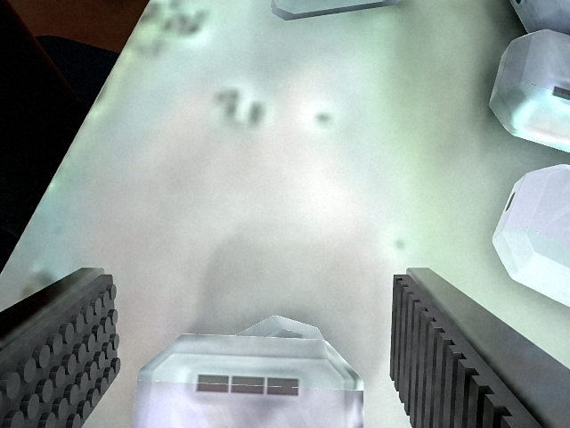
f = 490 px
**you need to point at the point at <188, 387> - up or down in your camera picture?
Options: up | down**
down

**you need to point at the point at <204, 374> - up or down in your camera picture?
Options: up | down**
down

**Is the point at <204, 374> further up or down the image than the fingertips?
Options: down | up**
down

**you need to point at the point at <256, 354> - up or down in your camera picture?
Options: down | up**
down

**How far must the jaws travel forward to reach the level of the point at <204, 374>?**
0.016m

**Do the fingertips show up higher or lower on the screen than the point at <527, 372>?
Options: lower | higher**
higher

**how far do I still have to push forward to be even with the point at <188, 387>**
0.015m

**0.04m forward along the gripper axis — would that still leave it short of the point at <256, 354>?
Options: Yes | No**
No

